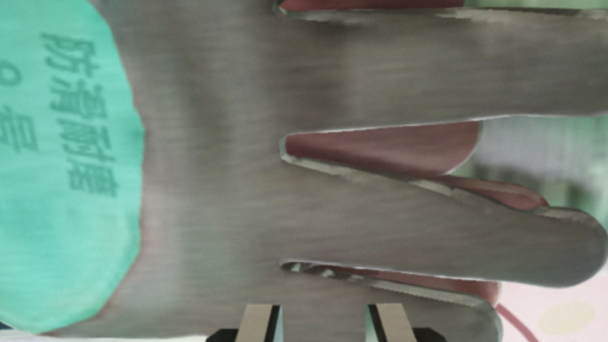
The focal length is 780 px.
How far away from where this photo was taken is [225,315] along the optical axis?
201 mm

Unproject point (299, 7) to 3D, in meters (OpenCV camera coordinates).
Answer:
(-0.001, -0.036, 0.174)

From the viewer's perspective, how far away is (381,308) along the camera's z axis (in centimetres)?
15.0

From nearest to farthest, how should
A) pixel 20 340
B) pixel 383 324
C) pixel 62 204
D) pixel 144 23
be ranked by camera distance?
pixel 383 324
pixel 144 23
pixel 62 204
pixel 20 340

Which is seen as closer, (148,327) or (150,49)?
(150,49)

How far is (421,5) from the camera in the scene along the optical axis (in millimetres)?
175

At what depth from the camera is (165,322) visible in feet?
0.67

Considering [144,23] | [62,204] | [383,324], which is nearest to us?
[383,324]

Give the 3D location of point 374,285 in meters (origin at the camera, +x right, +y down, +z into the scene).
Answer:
(0.018, 0.029, 0.200)

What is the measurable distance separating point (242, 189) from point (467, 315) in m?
0.07

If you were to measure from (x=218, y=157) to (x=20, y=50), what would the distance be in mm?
49

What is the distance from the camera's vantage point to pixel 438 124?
0.607 ft

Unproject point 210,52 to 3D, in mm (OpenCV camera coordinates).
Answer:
(-20, -26, 169)

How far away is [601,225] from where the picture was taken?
0.20 meters

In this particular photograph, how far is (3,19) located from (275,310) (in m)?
0.08

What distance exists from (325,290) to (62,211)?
0.223 ft

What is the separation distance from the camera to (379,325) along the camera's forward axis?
0.14m

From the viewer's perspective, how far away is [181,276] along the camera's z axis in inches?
7.73

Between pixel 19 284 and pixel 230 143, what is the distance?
6.9 cm

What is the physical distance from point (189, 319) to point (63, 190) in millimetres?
47

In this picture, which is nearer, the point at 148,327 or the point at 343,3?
the point at 343,3

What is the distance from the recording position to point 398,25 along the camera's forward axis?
0.17 meters

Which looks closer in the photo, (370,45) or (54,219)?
(370,45)
